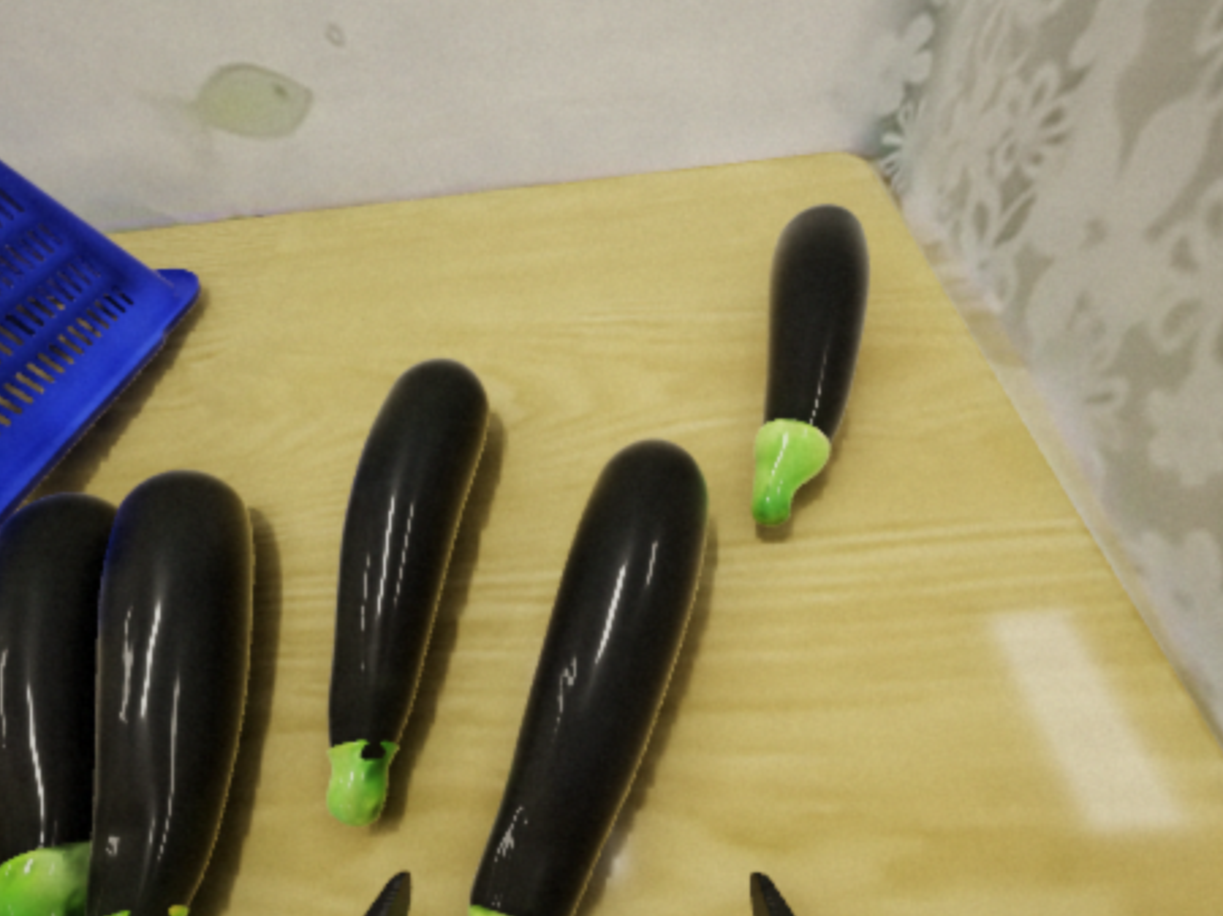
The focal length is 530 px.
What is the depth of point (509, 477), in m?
0.219
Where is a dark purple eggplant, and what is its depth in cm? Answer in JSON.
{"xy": [585, 718], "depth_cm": 13.2}
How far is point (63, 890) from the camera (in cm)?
13.4
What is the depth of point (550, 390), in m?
0.244
